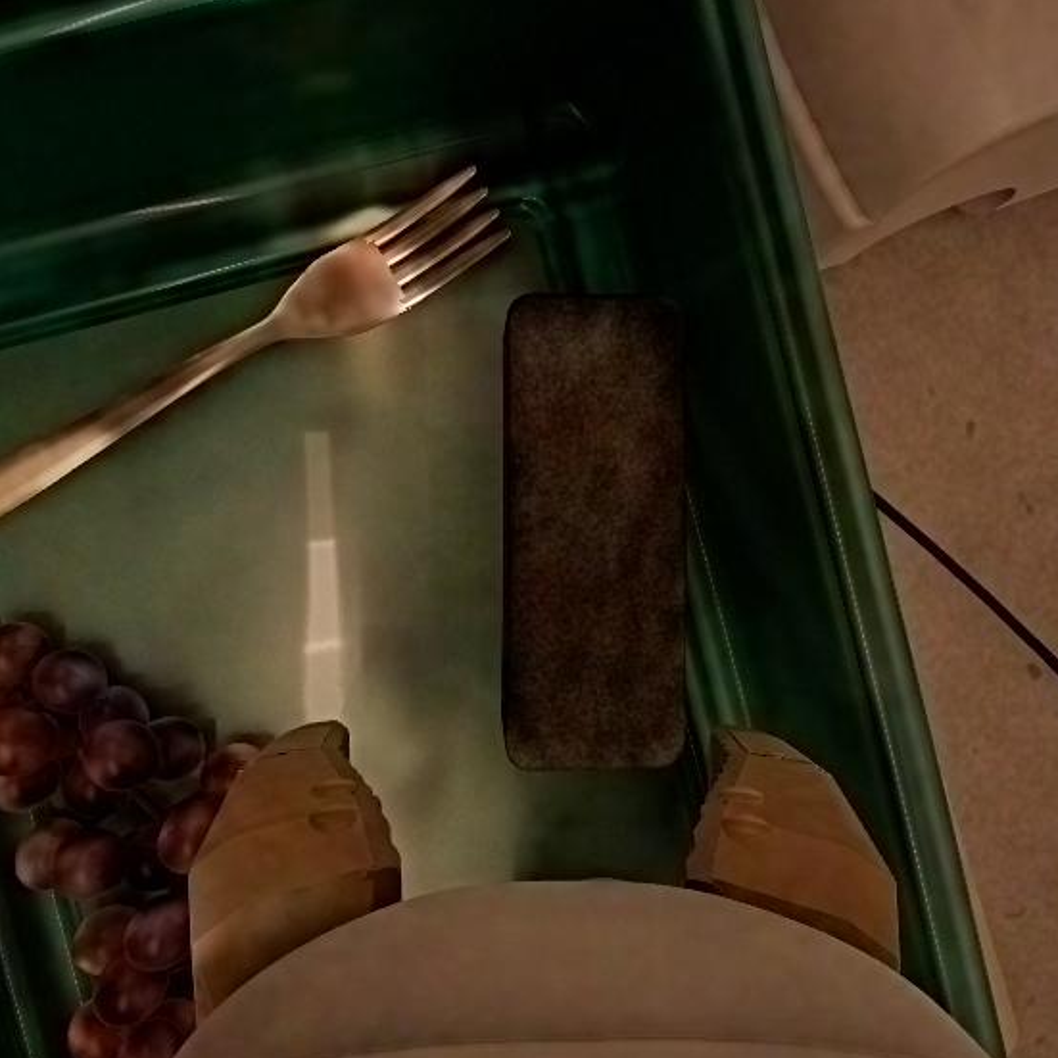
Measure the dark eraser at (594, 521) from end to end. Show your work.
Real size: about 12.5 cm
Endpoints: (594, 294), (594, 769)
Size in the image = 769 - 294 = 475 px
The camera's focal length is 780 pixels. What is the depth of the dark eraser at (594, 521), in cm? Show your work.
Distance from the camera = focal length * real size / size in the image = 780 * 12.5 / 475 = 20.5 cm
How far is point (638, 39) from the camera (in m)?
0.193
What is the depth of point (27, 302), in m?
0.224
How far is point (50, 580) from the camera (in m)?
0.228
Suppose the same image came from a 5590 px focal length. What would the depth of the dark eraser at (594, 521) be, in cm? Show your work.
Distance from the camera = focal length * real size / size in the image = 5590 * 12.5 / 475 = 147.1 cm
